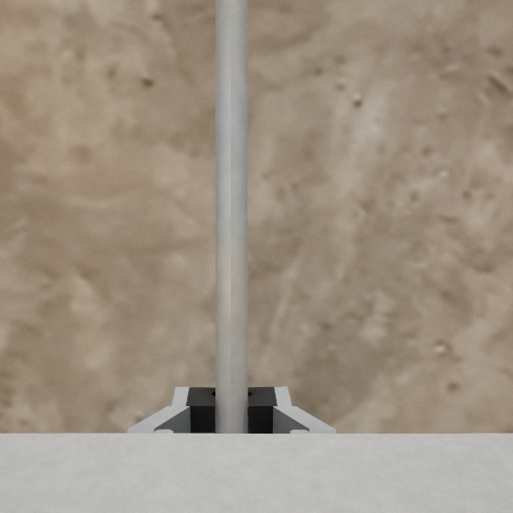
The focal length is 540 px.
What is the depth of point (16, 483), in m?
0.12
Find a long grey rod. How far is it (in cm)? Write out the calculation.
Pixel: (235, 365)
Opposite edges: (215, 216), (247, 216)
Span in the image = 247 - 215 = 32 px
Actual span ≈ 1.1 cm
Depth = focal length * actual span / span in the image = 540 * 1.1 / 32 = 18.6 cm
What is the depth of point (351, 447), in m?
0.14
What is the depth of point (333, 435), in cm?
14.5
